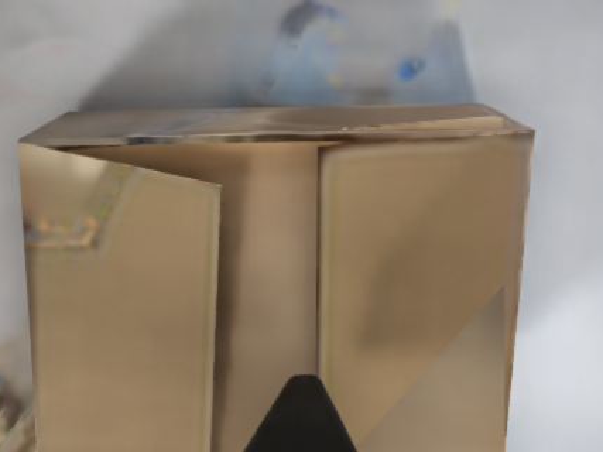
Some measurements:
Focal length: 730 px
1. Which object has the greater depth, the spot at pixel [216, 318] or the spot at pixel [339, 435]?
the spot at pixel [216, 318]
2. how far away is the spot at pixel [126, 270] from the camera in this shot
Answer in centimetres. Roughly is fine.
about 13 cm
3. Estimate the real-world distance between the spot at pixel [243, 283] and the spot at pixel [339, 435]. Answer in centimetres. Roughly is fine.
about 5 cm
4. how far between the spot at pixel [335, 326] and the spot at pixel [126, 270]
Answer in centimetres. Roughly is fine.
about 4 cm
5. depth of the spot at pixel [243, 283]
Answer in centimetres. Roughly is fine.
about 13 cm
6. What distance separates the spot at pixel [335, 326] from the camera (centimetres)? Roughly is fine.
about 13 cm
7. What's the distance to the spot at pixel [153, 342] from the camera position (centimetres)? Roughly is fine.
about 13 cm
